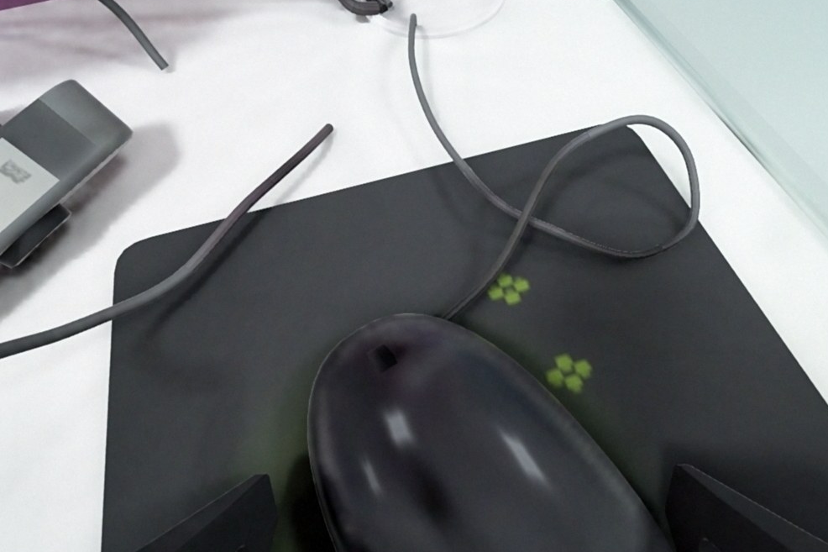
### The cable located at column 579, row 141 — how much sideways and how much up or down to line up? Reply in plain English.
In its own frame, the gripper should go toward the cable located at column 579, row 141 by 3.1 cm to the right and 7.0 cm up.

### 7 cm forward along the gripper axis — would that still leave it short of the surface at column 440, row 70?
yes

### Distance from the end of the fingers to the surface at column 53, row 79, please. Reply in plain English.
The distance separating the surface at column 53, row 79 from the fingertips is 24.4 cm.

